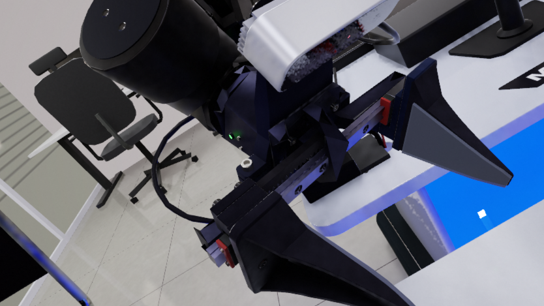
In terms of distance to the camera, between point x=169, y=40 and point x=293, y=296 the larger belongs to point x=293, y=296.
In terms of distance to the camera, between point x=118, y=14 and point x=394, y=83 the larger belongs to point x=394, y=83.
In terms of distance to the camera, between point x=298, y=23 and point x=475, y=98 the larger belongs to point x=475, y=98.
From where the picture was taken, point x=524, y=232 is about 247 mm away.
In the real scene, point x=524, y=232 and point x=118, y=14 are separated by 287 mm, point to point.
